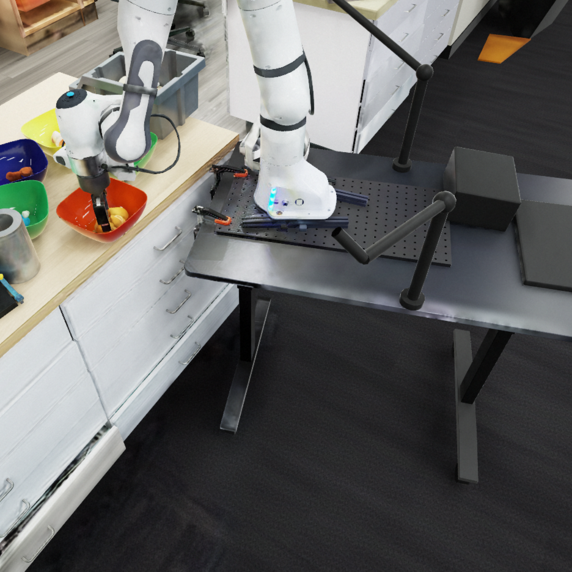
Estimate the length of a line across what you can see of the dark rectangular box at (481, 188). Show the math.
Actual size: about 21.1 cm
Endpoints: (443, 182), (520, 196)
Size in pixels = sqrt((520 - 443)^2 + (196 - 182)^2) = 78 px
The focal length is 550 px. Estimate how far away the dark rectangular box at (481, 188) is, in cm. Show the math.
Depth = focal length * actual size / size in pixels = 550 * 21.1 / 78 = 148.8 cm
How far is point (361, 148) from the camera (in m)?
2.973
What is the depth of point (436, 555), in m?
1.714
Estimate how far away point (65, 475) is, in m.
1.673
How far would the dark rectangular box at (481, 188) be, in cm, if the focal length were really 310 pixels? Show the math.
Depth = focal length * actual size / size in pixels = 310 * 21.1 / 78 = 83.9 cm
